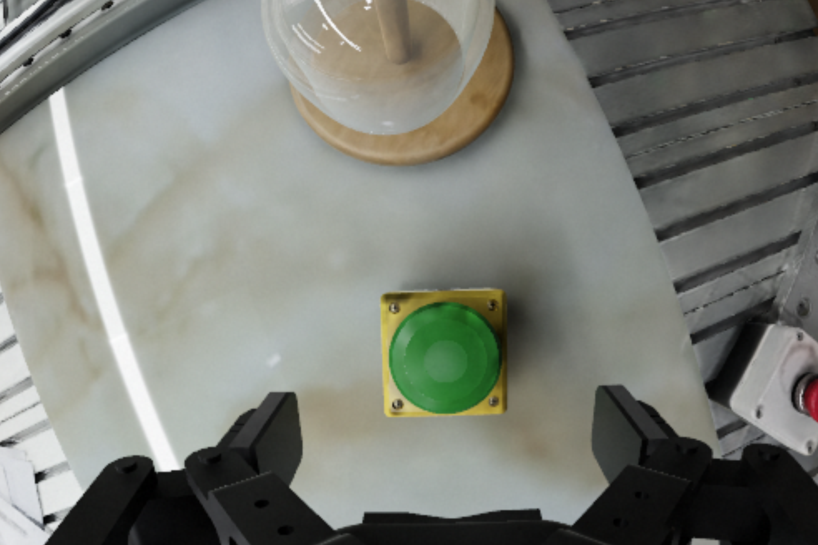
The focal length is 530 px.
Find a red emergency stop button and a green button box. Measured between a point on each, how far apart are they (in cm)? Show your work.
Red emergency stop button: pixel (780, 366), depth: about 28.8 cm
Green button box: pixel (461, 378), depth: about 27.2 cm
Offset in the image plane: about 21.0 cm
Depth offset = 28.8 - 27.2 = 1.6 cm
Distance = sqrt(offset in the image plane^2 + depth offset^2) = sqrt(21.0^2 + 1.6^2) = 21.1 cm
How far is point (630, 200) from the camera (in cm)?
34.4
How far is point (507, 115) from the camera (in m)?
0.34
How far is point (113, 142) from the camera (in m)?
0.35
